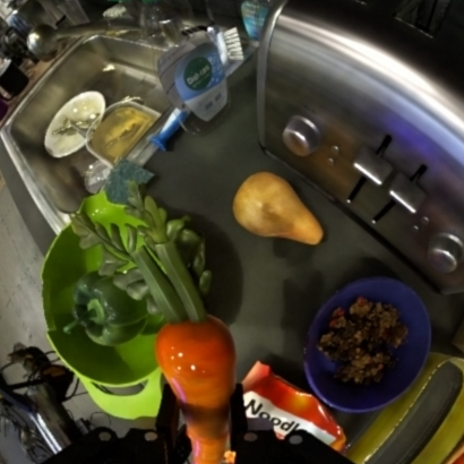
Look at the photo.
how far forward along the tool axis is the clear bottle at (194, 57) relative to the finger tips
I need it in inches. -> 5.3 in
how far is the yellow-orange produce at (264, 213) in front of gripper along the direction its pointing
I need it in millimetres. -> 131 mm
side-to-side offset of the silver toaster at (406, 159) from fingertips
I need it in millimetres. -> right 143 mm
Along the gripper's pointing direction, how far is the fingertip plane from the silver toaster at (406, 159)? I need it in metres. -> 0.026 m
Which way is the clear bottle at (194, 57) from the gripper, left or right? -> left
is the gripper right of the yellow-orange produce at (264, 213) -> no
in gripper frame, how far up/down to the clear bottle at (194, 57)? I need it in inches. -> up 10.7 in
